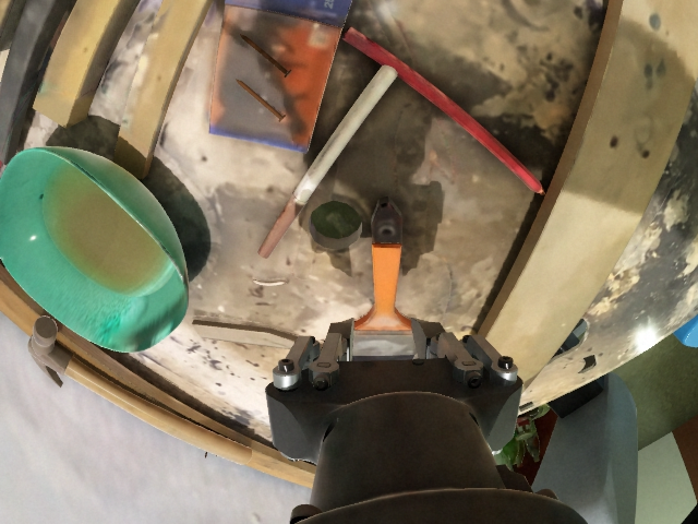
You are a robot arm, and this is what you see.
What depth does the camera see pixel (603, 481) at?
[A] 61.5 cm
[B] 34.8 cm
[B]
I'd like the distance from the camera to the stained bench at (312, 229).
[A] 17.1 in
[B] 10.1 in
[B]
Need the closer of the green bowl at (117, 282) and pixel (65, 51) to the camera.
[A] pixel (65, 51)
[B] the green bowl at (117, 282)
[A]
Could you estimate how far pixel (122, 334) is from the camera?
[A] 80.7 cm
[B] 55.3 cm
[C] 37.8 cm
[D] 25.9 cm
[D]
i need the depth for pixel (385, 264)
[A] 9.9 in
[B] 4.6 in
[A]
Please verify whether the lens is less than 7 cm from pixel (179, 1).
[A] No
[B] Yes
[A]
